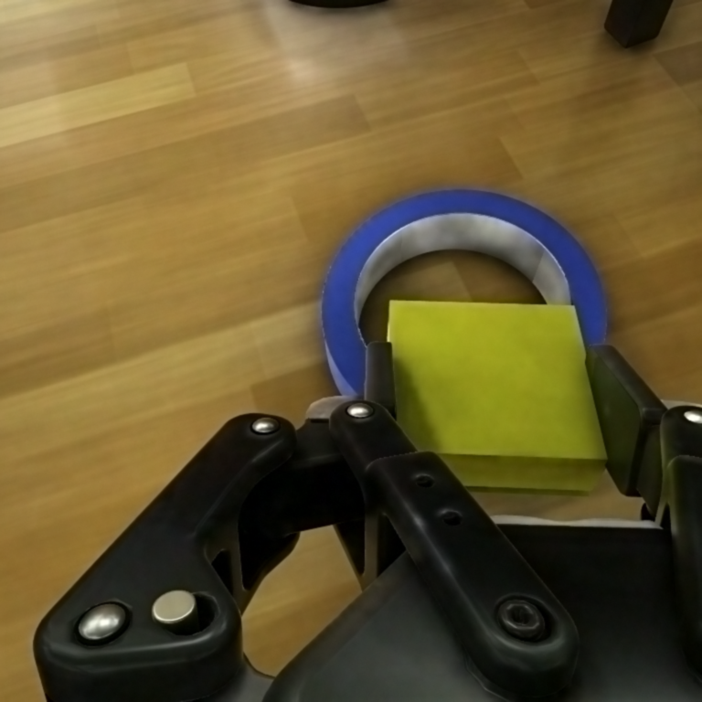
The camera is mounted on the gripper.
If the hand keeps moving straight where it points, how far until the fingertips are level with the blue tape roll at <518, 230>? Round it. Answer: about 8 cm
Tell me if the tool tip is pointed at the blue tape roll at <518, 230> with no more than 2 cm of miss. Answer: no
